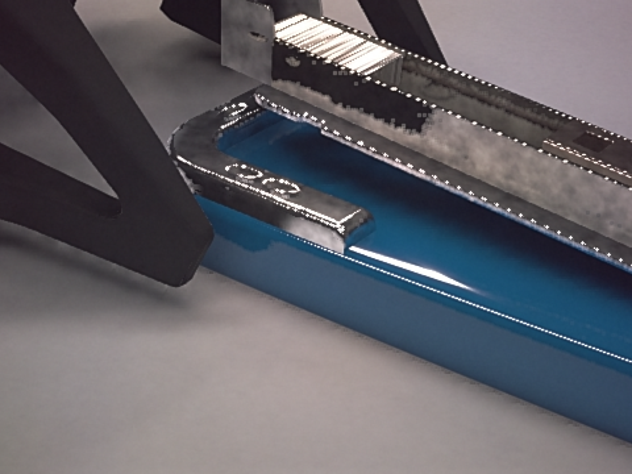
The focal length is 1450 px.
Prompt: i need the depth for the spot at (x=331, y=212)
Use meters. Reply in plain English.
Response: About 0.242m.

Prompt: Report the depth value at the spot at (x=152, y=86). Use meters. Reply in plain English.
Response: The spot at (x=152, y=86) sits about 0.325m away.

Prompt: What's the distance to the spot at (x=498, y=223) from the camera position, in meters? Reply in plain English.
Response: It's roughly 0.248m from the lens.

Prompt: What's the depth of the spot at (x=406, y=425) in this frame, in meters? Reply in plain English.
Response: The camera is 0.220m from the spot at (x=406, y=425).

Prompt: Of the spot at (x=389, y=29) and the spot at (x=45, y=28), which is a longer way from the camera? Reply in plain English.
Response: I'd go with the spot at (x=389, y=29).

Prompt: Tell me how far into the scene the spot at (x=223, y=443) sits, measured from the camera. Use meters. Reply in plain English.
Response: About 0.215m from the camera.

Prompt: Now find how far the spot at (x=331, y=212) is from the spot at (x=498, y=223). Use meters. Reply in plain English.
Response: The distance is about 0.029m.

